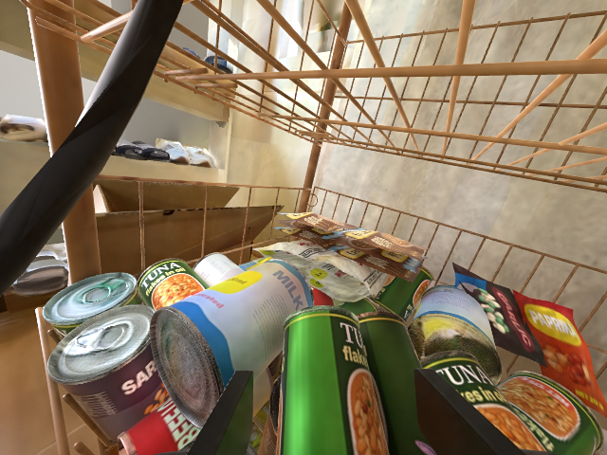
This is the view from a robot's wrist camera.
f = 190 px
Could you tell me how far apart the brown drink packet at (x=375, y=251) and the green tuna can at (x=323, y=421) really are in meters? No need to be exact.
0.19 metres
ok so the copper-brown wire rack at (x=533, y=68) and the brown drink packet at (x=375, y=251), which one is further away from the camera in this shot
the brown drink packet
Distance of the green tuna can at (x=323, y=421) from the lens in meters? No need to be exact.
0.08 metres
Quick sanity check: the spot at (x=91, y=242) more than 0.38 metres out from the camera? Write 1 for yes and 0 for no.
0
Find the distance between the copper-brown wire rack at (x=533, y=68) and the spot at (x=436, y=310). Answer in meters. No need to be exact.
0.21 metres
Is the camera more than 0.1 metres away from the spot at (x=91, y=263)? Write 1 for yes and 0 for no.
1
